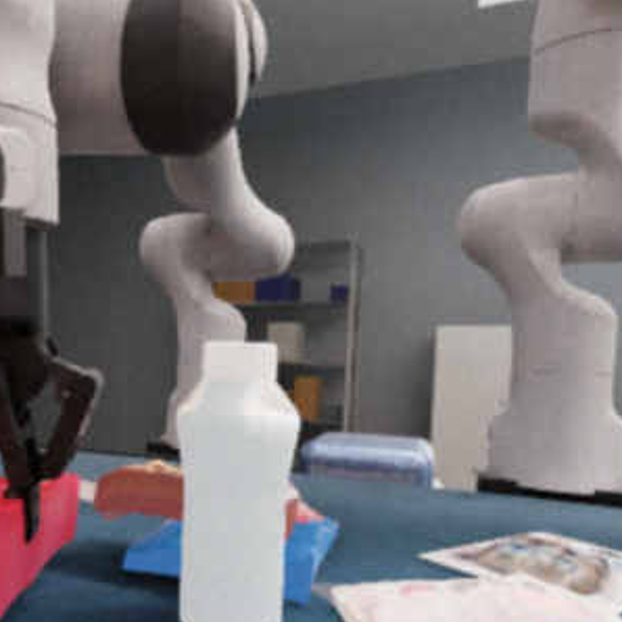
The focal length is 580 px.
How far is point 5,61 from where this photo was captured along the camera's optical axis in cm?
24.7

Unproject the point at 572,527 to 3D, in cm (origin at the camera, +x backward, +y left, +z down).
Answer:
(-61.1, -24.9, 22.0)

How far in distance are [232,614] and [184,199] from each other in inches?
27.07

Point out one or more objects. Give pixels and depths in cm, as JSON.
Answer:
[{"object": "white bottle", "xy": [247, 439], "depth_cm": 28.5}]

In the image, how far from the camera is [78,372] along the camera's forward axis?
278mm

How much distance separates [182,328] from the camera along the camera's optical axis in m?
0.929

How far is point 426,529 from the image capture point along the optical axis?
55.6cm

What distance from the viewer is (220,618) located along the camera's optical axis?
0.914 ft

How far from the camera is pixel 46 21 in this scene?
270 millimetres

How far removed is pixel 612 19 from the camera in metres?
0.770

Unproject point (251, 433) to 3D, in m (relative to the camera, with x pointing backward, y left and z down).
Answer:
(-0.285, 0.032, 0.063)

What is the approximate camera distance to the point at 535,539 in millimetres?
473
